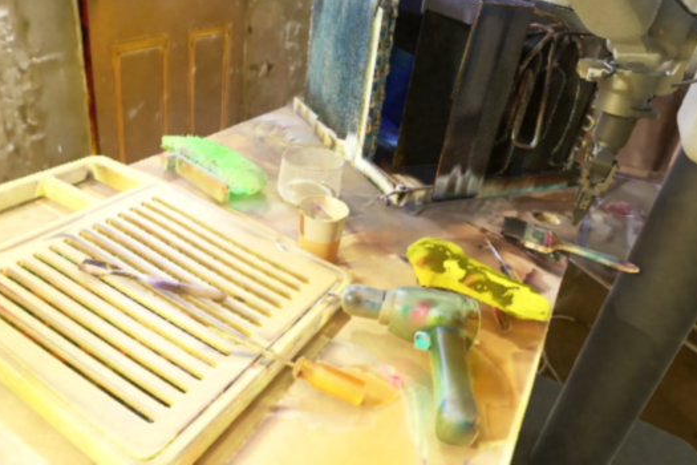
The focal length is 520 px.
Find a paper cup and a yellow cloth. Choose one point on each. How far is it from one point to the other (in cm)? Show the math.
Paper cup: at (319, 221), depth ≈ 71.9 cm
Yellow cloth: at (441, 255), depth ≈ 71.0 cm
Offset across the image ≈ 17.3 cm
Depth offset = 71.9 - 71.0 = 0.9 cm
Distance = √(offset across the image² + depth offset²) = √(17.3² + 0.9²) = 17.3 cm
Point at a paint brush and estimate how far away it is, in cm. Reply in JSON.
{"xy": [546, 237], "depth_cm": 87.3}
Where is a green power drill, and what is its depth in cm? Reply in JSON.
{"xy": [429, 323], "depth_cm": 60.3}
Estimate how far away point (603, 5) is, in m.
0.584
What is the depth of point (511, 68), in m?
0.906
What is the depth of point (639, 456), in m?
1.169
